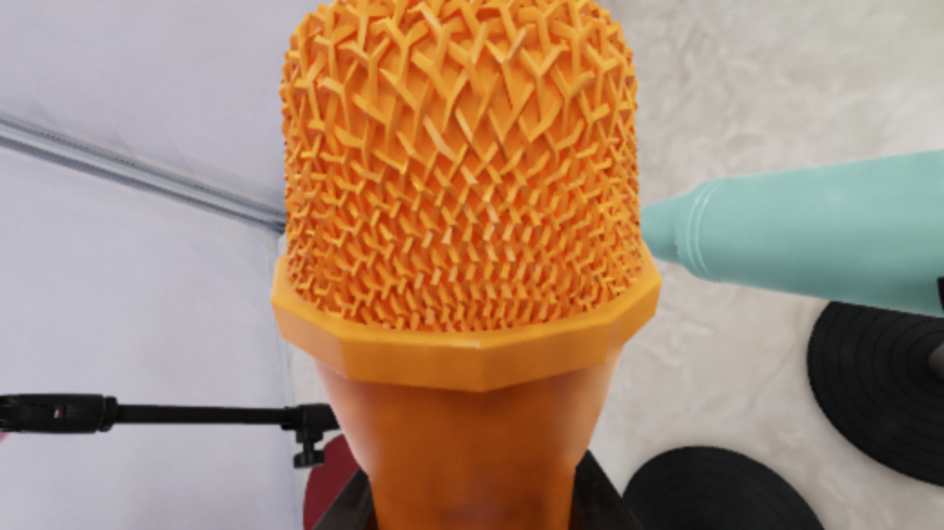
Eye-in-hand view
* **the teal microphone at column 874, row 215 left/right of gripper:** right
